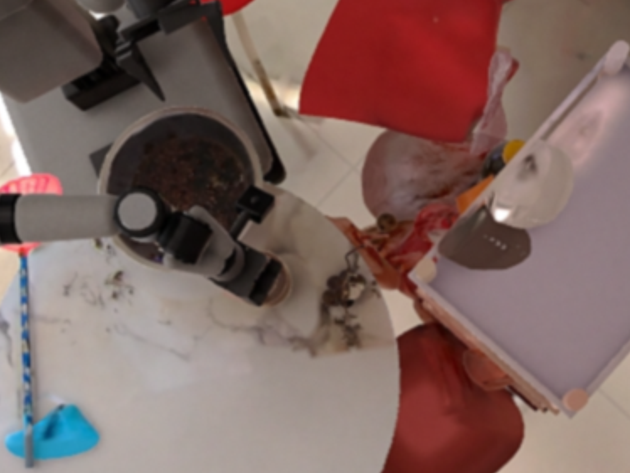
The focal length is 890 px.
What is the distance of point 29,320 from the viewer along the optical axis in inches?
58.79

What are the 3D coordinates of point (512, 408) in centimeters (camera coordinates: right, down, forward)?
(33.4, 28.9, 150.0)

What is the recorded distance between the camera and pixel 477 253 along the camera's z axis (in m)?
1.16

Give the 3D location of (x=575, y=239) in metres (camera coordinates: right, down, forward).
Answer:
(0.342, 0.004, 1.165)

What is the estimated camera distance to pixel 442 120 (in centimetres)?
164.3

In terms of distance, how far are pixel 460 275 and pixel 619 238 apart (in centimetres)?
21.0

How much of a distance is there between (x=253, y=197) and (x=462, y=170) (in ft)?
2.26

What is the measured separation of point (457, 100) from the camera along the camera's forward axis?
164.9 centimetres

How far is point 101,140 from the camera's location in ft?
5.94

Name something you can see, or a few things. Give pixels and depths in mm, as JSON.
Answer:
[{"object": "red chair", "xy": [396, 56], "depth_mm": 1701}]

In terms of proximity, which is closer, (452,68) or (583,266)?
(583,266)

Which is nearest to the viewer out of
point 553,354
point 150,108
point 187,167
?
point 553,354

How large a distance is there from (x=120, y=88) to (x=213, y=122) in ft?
1.46

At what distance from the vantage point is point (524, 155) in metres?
1.18

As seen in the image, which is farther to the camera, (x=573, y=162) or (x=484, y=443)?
(x=484, y=443)

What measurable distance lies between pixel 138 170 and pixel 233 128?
0.19 metres

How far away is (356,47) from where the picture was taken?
1.71 meters

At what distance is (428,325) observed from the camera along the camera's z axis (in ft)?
5.08
